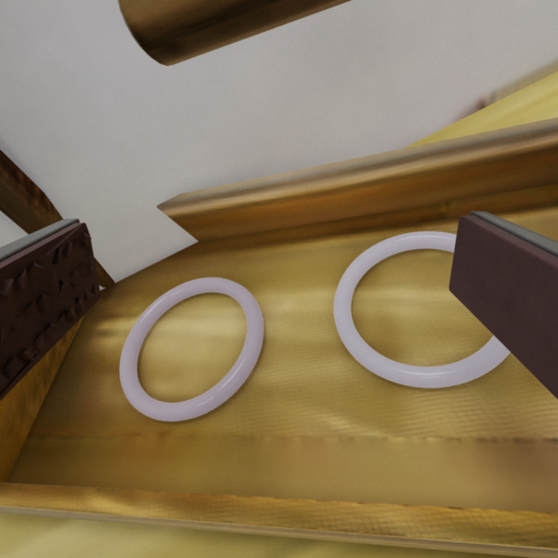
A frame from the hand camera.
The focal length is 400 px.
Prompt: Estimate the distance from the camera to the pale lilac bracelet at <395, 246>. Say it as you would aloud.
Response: one hundred seventy-eight millimetres

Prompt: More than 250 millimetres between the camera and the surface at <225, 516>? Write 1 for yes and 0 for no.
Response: 0

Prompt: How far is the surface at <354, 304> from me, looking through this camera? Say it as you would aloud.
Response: one hundred seventy-four millimetres

